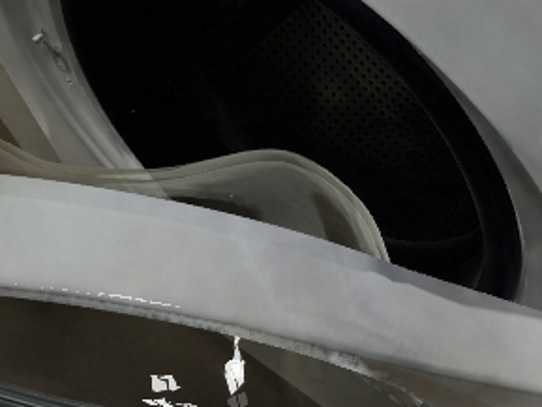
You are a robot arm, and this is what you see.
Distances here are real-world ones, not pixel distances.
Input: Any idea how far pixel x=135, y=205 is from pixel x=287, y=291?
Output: about 61 mm
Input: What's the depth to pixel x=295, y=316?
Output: about 205 mm
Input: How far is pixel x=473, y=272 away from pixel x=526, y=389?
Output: about 258 mm
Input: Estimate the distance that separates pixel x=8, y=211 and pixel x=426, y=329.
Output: about 156 mm
